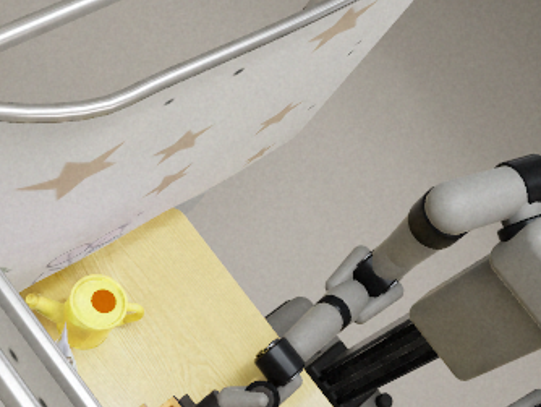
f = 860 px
(1) Quick check: how far is the yellow watering can at (96,305) from the spot at (512,235)? A rough figure will do.
Solution: 0.7 m.
(2) Checking: how far is the spot at (336,351) from my camera right now? A rough figure will do.
Solution: 2.2 m.
(3) Give the 3D distance separating the spot at (540,222) and the spot at (336,351). A rough figure will do.
Solution: 1.0 m.
(4) Judging from the image, how far is the spot at (0,291) from the spot at (101,339)? A rough figure will do.
Solution: 0.8 m.
(5) How far into the scene is the yellow watering can at (96,305), counting from the camera? A rough figure will do.
Solution: 1.5 m.
(6) The spot at (0,291) and the spot at (512,235): which one is nearer to the camera?
Solution: The spot at (0,291).
(7) Work out how far the spot at (540,222) is from the camera's viewpoint. A rough figure will do.
Solution: 1.3 m.
